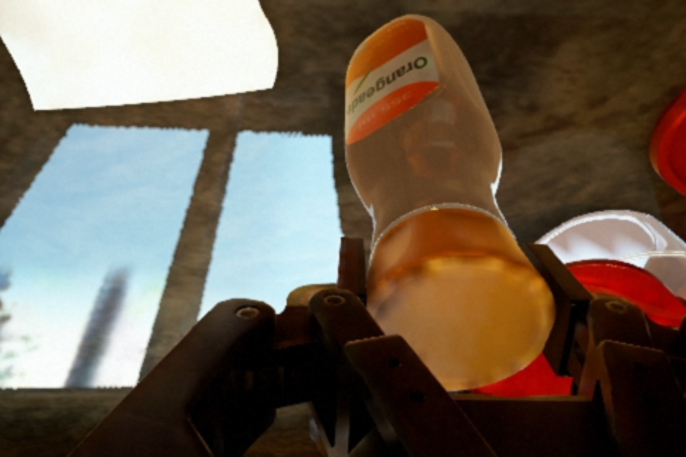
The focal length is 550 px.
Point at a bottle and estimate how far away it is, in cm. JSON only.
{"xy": [447, 142], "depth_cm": 17.9}
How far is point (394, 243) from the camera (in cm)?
14.7
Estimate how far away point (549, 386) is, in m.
0.425
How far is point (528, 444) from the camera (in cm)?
8.5
